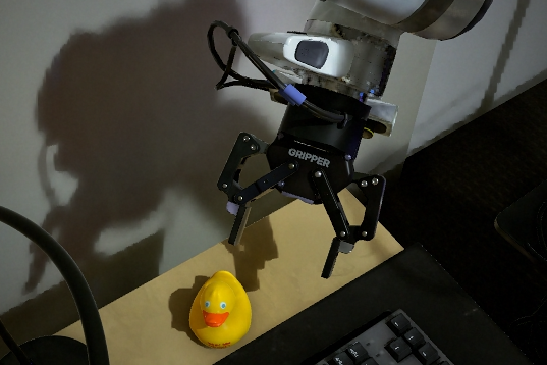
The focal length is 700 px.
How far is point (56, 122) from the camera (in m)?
0.993
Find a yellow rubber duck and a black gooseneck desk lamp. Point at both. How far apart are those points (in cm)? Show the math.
Yellow rubber duck: pixel (203, 312), depth ~ 68.6 cm
Black gooseneck desk lamp: pixel (66, 351), depth ~ 69.2 cm
Gap in the image plane ~ 14.1 cm
Depth gap = 69.2 - 68.6 = 0.6 cm
Total distance = sqrt(gap in the image plane**2 + depth gap**2) = sqrt(14.1**2 + 0.6**2) = 14.1 cm
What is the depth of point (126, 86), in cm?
102.3
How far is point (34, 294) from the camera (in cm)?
123.5
